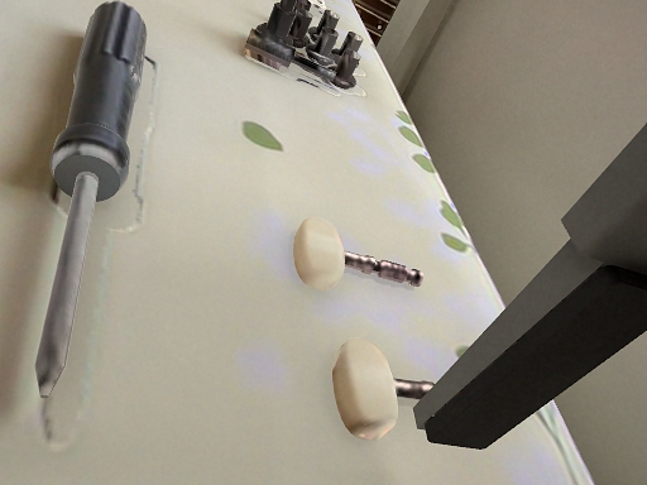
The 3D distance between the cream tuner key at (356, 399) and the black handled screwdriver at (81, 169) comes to 79 mm.
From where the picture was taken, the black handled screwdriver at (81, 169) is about 121 mm away.
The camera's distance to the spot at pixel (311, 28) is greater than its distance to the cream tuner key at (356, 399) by 143 mm.
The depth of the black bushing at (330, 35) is 234 mm.
